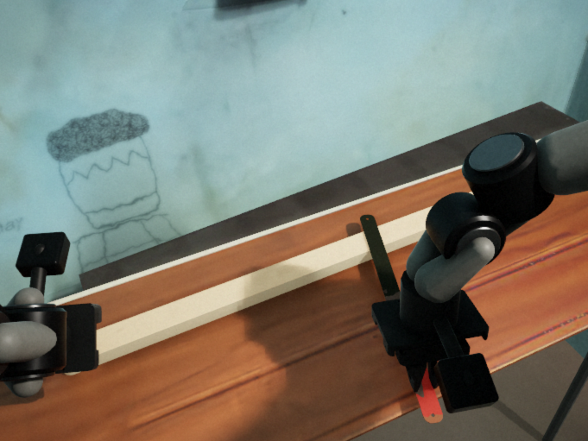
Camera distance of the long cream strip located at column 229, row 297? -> 66.7 centimetres.
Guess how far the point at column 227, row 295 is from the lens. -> 66.9 centimetres.
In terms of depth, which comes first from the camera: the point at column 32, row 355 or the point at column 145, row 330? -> The point at column 32, row 355.
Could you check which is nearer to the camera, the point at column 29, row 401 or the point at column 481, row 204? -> The point at column 481, row 204.
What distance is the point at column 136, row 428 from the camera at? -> 58.3 centimetres.
